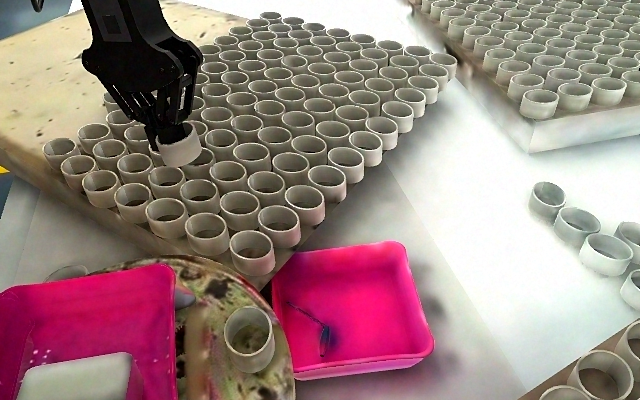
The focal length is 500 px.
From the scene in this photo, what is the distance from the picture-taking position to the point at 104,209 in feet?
1.408

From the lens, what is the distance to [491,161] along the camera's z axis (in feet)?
1.674

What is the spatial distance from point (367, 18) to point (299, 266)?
1.778 ft

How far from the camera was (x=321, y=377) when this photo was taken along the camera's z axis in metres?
0.332

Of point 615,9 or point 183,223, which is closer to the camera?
point 183,223

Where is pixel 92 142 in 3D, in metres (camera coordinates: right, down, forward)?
(-0.215, -0.054, 0.472)

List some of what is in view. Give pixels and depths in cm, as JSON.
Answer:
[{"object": "rings", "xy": [298, 73], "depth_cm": 57.2}, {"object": "pink tray", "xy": [322, 281], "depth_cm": 39.7}, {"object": "ring", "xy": [238, 318], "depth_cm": 30.2}]

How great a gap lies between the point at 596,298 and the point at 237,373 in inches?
10.81

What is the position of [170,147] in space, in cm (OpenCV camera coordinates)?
(-10.2, -3.6, 34.1)

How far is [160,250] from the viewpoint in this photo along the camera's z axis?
1.345 feet

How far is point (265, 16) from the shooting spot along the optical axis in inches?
27.45

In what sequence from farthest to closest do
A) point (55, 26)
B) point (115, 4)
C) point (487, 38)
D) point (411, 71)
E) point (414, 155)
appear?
point (55, 26) > point (487, 38) > point (411, 71) > point (414, 155) > point (115, 4)

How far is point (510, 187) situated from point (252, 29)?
0.383m

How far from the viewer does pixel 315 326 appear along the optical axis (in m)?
0.365

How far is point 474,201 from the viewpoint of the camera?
0.466 meters

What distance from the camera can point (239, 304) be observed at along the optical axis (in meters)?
0.324

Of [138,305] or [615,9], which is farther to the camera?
[615,9]

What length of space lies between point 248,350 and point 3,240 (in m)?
0.288
